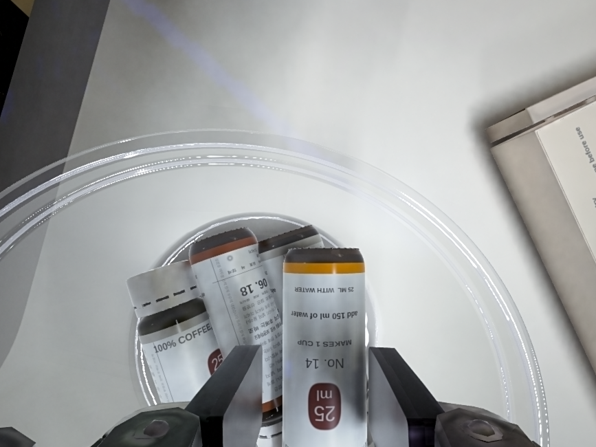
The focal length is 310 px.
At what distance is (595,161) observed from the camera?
112 millimetres

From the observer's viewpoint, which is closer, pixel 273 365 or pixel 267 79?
pixel 273 365

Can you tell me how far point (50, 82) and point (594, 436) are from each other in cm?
27.9

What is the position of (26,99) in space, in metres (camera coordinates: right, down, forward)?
(-0.108, -0.049, 0.133)

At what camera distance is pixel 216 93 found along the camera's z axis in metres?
0.133

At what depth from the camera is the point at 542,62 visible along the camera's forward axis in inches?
5.70

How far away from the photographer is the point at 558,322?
135 mm

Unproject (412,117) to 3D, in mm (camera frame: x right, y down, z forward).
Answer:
(51, -47, 138)

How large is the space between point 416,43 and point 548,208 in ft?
0.295

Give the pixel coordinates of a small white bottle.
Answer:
[309,277]

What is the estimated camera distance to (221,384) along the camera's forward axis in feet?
0.196

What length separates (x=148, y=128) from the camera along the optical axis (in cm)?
13.0

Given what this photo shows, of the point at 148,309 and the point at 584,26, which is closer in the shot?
the point at 148,309

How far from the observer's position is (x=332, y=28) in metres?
0.139

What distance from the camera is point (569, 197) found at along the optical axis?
10.9 centimetres

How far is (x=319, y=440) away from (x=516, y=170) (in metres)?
0.126

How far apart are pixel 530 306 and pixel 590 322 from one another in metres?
0.021

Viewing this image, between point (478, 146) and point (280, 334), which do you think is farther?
point (478, 146)
